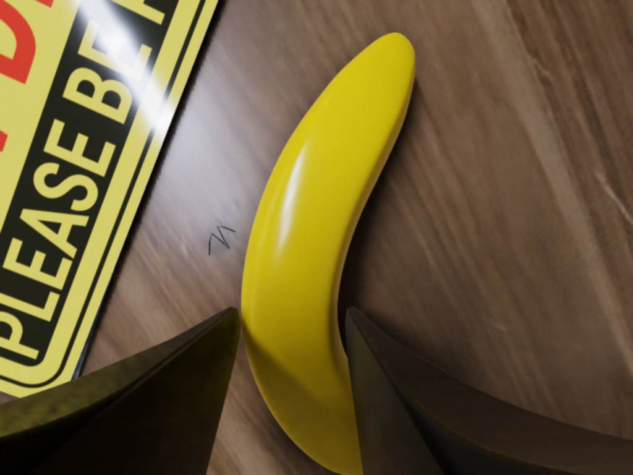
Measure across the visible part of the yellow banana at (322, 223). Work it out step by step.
True size ~ 12.1 cm
Endpoints: (294, 442), (342, 68)
Size in the image = sqrt((342 - 294)**2 + (442 - 68)**2) = 377 px
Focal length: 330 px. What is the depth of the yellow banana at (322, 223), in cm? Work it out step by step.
Distance = focal length * true size / size in the image = 330 * 12.1 / 377 = 10.6 cm
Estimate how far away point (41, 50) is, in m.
0.116
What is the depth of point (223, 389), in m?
0.102
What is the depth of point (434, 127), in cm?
13.1
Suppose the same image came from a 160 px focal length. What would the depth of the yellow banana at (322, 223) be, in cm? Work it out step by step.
Distance = focal length * true size / size in the image = 160 * 12.1 / 377 = 5.1 cm
